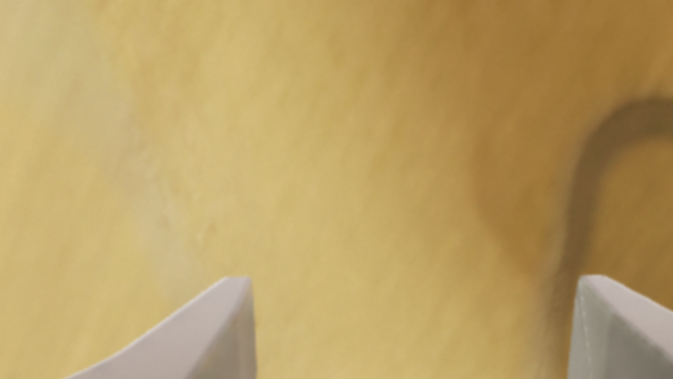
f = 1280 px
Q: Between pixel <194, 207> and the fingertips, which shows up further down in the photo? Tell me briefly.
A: In the photo, the fingertips appear further down.
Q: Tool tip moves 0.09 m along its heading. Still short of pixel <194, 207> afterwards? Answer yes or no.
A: No.
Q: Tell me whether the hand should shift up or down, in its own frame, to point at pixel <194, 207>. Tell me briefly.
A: It's down in the gripper's frame.
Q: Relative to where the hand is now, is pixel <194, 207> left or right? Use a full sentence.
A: The side of the gripper that pixel <194, 207> is on is the left.
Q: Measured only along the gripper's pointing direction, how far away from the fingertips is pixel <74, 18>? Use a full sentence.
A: Looking down the gripper's axis, the fingertips are behind pixel <74, 18> by 0.055 m.
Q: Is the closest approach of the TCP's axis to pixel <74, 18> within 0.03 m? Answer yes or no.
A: No.
